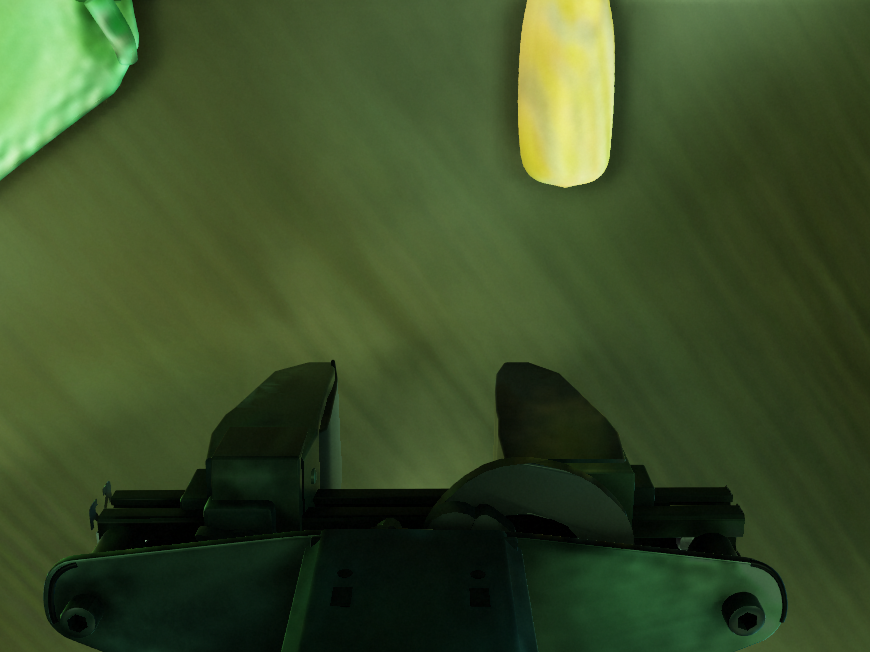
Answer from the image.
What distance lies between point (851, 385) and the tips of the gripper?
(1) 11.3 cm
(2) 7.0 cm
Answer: (1)
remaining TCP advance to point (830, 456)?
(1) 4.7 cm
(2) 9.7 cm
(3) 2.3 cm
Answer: (1)
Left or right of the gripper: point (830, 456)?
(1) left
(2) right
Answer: (2)
